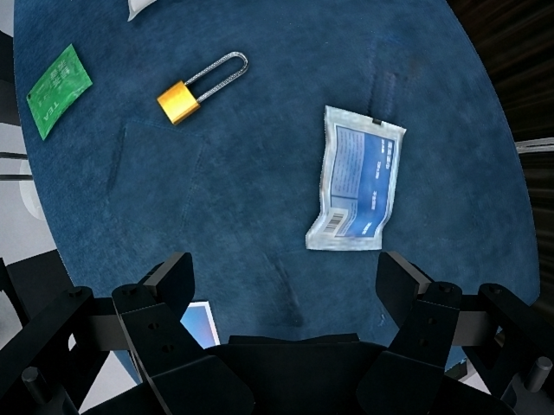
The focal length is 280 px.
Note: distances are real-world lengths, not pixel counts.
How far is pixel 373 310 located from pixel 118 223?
11.68 inches

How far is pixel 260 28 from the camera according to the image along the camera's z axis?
0.255 m

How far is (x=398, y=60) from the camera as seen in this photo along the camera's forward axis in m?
0.260

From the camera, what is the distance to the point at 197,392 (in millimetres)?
33

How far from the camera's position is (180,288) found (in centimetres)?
10.3

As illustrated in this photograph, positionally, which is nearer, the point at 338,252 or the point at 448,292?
the point at 448,292

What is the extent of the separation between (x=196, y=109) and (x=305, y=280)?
20.5 centimetres

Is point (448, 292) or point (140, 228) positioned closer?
point (448, 292)

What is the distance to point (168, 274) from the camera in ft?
0.304

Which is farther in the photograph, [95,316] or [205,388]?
[95,316]

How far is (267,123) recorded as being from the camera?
0.263 m

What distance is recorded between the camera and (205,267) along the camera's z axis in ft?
0.898

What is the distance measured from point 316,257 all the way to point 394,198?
102 millimetres

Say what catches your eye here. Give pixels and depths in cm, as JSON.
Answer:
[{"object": "green packet", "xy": [41, 105], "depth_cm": 24.7}, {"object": "yellow padlock", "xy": [183, 105], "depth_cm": 24.8}]

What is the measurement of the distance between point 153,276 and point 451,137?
318 millimetres

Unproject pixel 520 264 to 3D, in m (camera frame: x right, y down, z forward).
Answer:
(0.347, 0.081, 0.283)

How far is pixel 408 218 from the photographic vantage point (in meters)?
0.273

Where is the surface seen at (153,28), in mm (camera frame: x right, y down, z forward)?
(-142, -206, 252)
